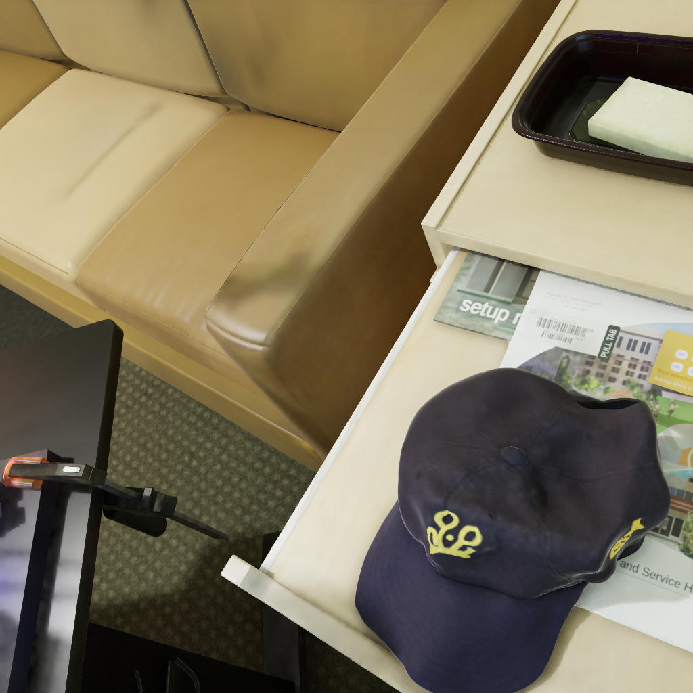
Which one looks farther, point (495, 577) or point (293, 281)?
point (293, 281)

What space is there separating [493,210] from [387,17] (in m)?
0.497

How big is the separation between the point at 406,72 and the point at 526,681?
27.42 inches

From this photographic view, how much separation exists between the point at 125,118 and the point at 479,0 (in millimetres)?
874

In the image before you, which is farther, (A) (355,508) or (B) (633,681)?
(A) (355,508)

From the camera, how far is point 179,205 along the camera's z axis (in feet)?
4.177

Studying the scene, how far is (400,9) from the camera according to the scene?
0.995 metres

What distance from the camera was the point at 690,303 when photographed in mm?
568

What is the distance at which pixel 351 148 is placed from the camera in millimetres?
834

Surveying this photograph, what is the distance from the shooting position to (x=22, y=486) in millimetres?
630

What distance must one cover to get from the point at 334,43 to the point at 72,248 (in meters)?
0.624

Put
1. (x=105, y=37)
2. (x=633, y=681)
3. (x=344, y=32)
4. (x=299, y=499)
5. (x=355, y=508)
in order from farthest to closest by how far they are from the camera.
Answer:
(x=105, y=37) > (x=299, y=499) > (x=344, y=32) > (x=355, y=508) > (x=633, y=681)

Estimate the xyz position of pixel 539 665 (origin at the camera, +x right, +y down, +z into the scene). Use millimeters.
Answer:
(133, 219, 482)

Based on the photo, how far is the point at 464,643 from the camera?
0.484 m

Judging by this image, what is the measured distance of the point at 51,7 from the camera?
157.4 centimetres

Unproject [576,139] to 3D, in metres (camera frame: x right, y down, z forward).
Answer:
(0.221, -0.199, 0.675)

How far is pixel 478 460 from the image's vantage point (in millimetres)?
491
